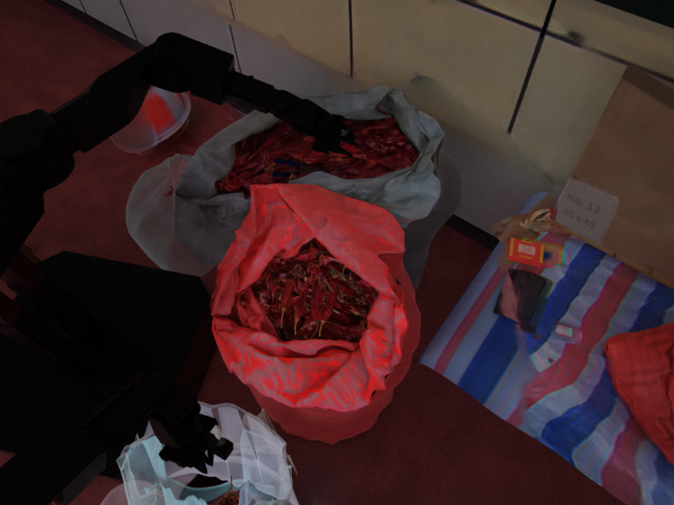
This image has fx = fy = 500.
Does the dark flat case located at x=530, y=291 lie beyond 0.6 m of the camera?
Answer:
yep
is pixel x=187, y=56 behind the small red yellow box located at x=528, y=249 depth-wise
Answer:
nope
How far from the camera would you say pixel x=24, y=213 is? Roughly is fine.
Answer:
1.0 m
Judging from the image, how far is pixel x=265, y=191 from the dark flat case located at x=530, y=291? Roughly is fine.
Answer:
0.7 m
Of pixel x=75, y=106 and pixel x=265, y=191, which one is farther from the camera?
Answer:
pixel x=265, y=191
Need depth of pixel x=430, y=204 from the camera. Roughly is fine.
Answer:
1.2 m
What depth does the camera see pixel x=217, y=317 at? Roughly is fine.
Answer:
1.2 m
